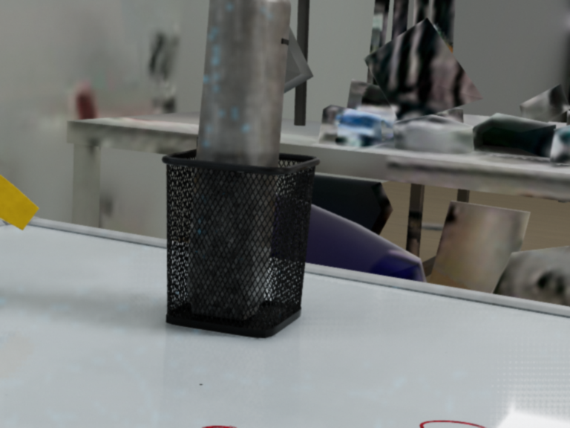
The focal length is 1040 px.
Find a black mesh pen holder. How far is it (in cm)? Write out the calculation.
Position in the image: (279, 314)
Opposite edges: (233, 334), (241, 164)
Size in the image = sqrt((241 - 233)^2 + (334 - 164)^2) = 170 px
Real size ≈ 10.6 cm
Depth = focal length * real size / size in the image = 1040 * 10.6 / 170 = 64.8 cm
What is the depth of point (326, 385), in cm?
56.0
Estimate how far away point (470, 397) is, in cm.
55.4
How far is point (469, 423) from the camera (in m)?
0.515
